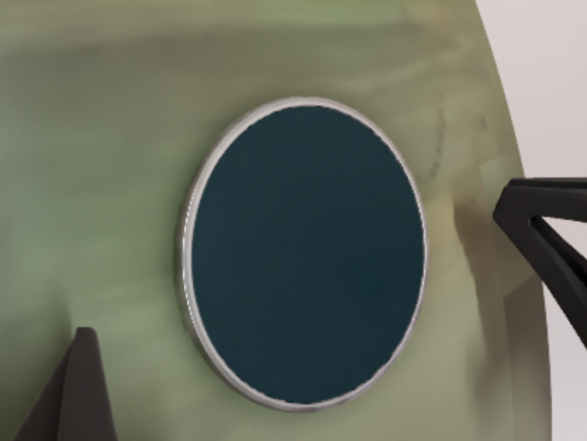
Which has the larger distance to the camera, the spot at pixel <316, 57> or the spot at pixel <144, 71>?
the spot at pixel <316, 57>
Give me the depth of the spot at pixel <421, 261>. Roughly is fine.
approximately 21 cm
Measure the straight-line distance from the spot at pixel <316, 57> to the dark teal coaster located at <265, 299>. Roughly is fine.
approximately 9 cm
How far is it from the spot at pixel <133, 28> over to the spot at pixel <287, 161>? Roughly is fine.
approximately 6 cm
